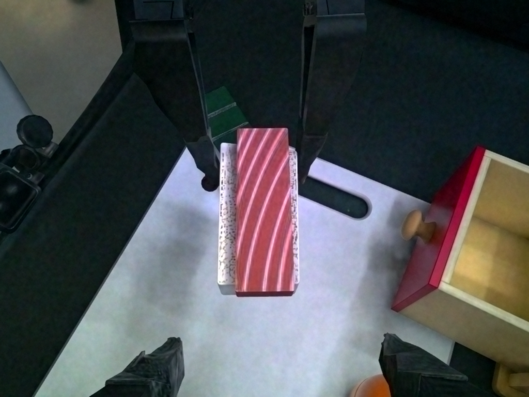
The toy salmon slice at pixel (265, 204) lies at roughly 18.3 cm from the camera.
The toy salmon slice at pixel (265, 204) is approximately 2.3 cm in width.
